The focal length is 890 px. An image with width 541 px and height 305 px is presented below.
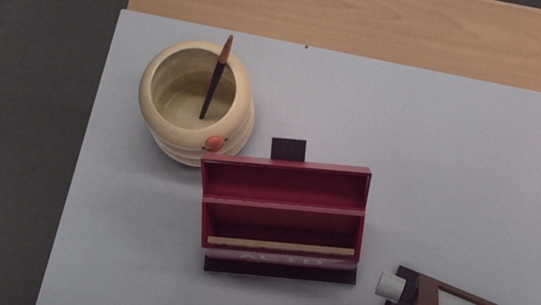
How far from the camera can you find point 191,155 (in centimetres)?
83.9

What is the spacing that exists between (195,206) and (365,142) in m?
0.183

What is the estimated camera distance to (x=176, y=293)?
0.861 m

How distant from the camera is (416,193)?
34.68 inches

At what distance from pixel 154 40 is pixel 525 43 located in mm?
392

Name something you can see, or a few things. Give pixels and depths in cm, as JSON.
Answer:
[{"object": "square wooden board", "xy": [252, 243], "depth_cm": 76.2}, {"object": "brush", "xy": [229, 41], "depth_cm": 77.6}]

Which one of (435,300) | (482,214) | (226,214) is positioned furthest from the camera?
(482,214)

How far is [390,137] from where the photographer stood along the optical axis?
2.940ft

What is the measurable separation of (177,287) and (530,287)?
13.42 inches

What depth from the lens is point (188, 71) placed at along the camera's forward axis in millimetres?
886

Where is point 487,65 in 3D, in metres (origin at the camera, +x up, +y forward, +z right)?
(0.091, 0.937, 0.229)

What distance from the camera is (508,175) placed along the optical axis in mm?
884

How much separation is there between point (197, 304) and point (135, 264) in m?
0.073

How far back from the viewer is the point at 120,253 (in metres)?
0.871

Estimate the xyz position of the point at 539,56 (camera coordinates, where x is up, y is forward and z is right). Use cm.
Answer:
(10.1, 93.8, 28.4)

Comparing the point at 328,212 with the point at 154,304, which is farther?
the point at 154,304

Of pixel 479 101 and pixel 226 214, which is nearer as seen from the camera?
pixel 226 214

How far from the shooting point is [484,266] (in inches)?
33.92
